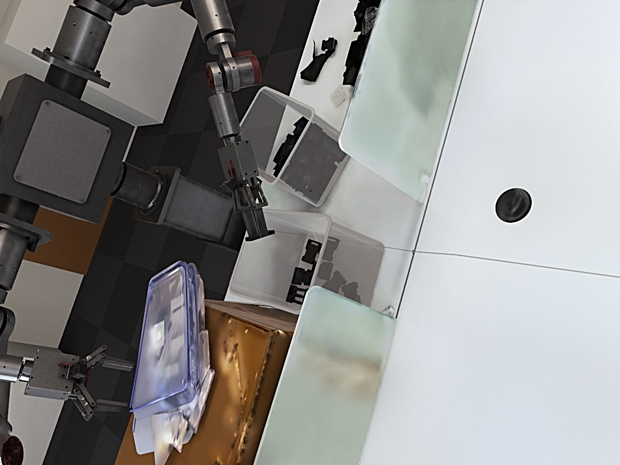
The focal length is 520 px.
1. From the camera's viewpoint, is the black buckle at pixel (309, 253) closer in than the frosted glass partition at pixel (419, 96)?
no
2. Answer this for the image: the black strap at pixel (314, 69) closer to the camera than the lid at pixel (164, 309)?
no
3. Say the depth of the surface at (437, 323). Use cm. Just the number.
104.1
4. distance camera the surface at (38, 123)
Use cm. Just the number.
120.5
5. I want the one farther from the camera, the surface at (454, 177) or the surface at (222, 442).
surface at (454, 177)
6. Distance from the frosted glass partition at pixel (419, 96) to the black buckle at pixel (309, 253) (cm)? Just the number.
47.8
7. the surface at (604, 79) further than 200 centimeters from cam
no
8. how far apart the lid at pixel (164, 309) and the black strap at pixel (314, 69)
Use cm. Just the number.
87.0
